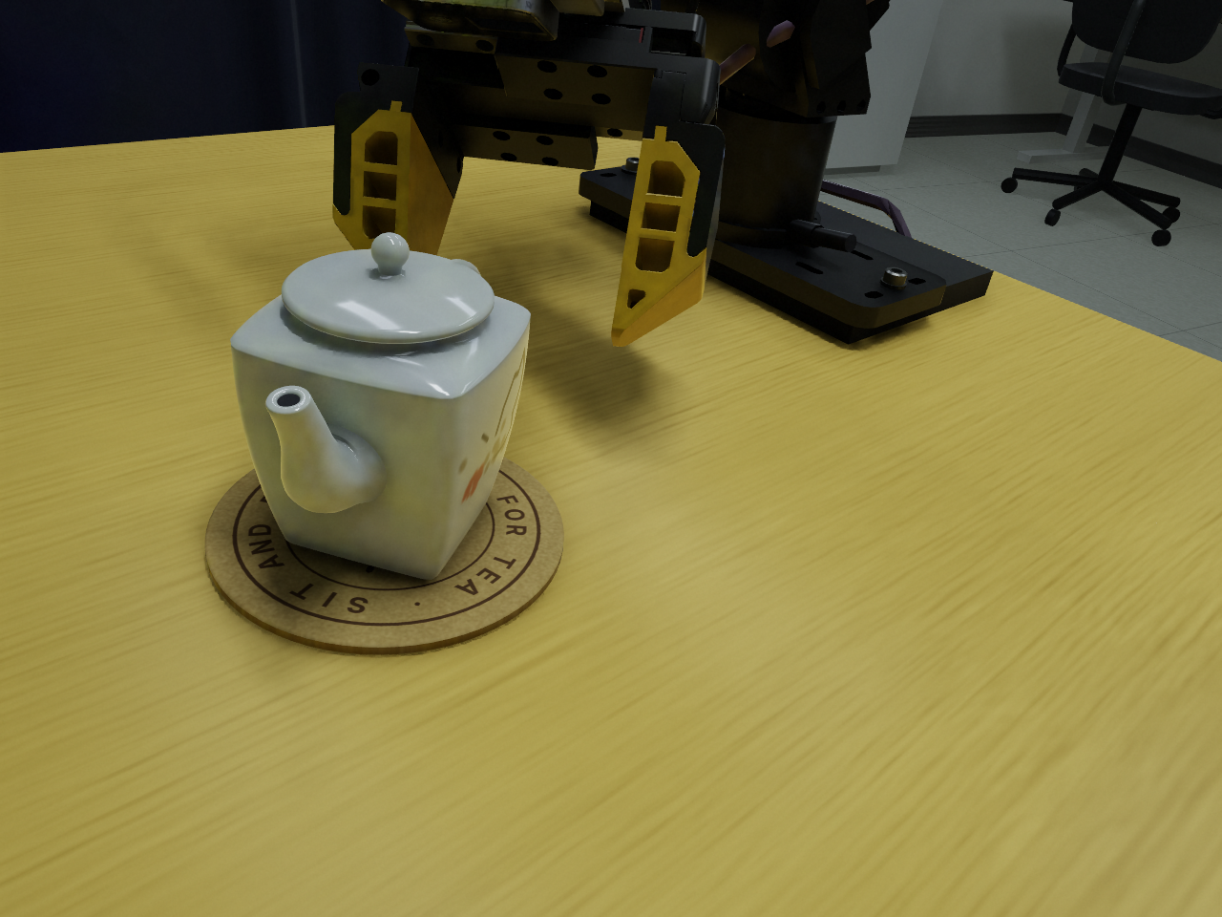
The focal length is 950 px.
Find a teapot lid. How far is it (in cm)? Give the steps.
Location: (389, 276)
Edges: (281, 287), (491, 287)
Apparent span = 491 − 281 = 210 px
Real span ≈ 5.0 cm
Depth = focal length × real span / apparent span = 950 × 5.0 / 210 = 22.6 cm
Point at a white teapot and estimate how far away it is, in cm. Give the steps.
Location: (411, 436)
Edges: (245, 436), (508, 438)
Apparent span = √((508 − 245)² + (438 − 436)²) = 263 px
Real span ≈ 6.7 cm
Depth = focal length × real span / apparent span = 950 × 6.7 / 263 = 24.2 cm
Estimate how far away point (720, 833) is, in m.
0.206
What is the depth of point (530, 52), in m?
0.297
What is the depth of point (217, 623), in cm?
24.0
